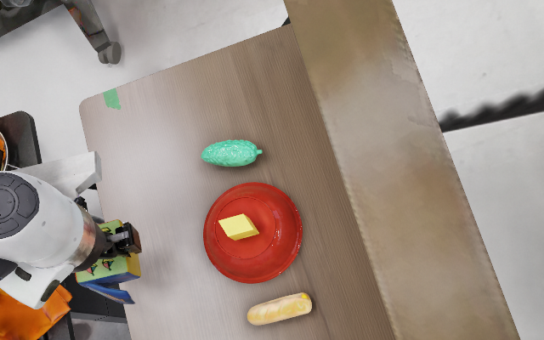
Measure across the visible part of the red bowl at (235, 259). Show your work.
Physical span ~ 15.7 cm
Opposite edges: (216, 268), (288, 197)
Apparent span = sqrt((288 - 216)**2 + (268 - 197)**2) = 101 px
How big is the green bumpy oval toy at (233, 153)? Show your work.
Physical span ~ 9.5 cm
Opposite edges: (202, 153), (261, 153)
Apparent span = 261 - 202 = 59 px
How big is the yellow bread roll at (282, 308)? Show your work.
Physical span ~ 9.9 cm
Opposite edges: (247, 317), (311, 301)
Apparent span = sqrt((311 - 247)**2 + (317 - 301)**2) = 66 px
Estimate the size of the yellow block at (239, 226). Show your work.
Physical span ~ 4.2 cm
Opposite edges: (224, 231), (252, 223)
Apparent span = sqrt((252 - 224)**2 + (231 - 223)**2) = 29 px
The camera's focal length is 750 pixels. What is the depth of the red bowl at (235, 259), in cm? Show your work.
Distance = focal length * physical span / apparent span = 750 * 15.7 / 101 = 116.6 cm
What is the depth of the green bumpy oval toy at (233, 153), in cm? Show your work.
Distance = focal length * physical span / apparent span = 750 * 9.5 / 59 = 120.8 cm
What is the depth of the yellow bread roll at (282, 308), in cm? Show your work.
Distance = focal length * physical span / apparent span = 750 * 9.9 / 66 = 112.5 cm
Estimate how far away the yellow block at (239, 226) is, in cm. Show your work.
Distance = focal length * physical span / apparent span = 750 * 4.2 / 29 = 108.6 cm
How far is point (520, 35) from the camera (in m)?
1.834
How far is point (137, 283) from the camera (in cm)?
118.8
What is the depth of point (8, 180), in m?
0.747
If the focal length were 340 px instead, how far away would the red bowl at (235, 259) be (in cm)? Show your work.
Distance = focal length * physical span / apparent span = 340 * 15.7 / 101 = 52.9 cm
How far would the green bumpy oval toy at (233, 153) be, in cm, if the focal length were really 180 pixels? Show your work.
Distance = focal length * physical span / apparent span = 180 * 9.5 / 59 = 29.0 cm
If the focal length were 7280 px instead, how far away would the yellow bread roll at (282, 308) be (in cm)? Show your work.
Distance = focal length * physical span / apparent span = 7280 * 9.9 / 66 = 1092.0 cm
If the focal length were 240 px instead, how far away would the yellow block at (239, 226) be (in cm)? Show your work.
Distance = focal length * physical span / apparent span = 240 * 4.2 / 29 = 34.8 cm
